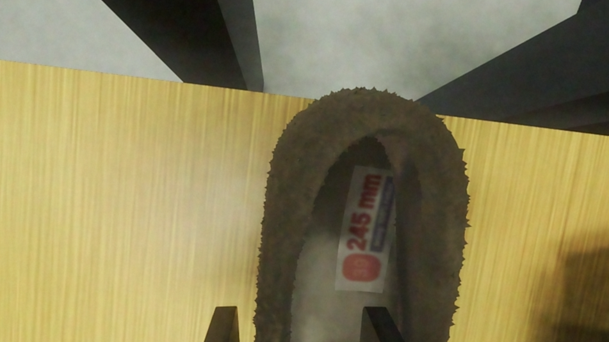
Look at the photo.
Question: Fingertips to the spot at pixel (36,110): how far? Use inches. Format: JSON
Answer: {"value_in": 7.3}

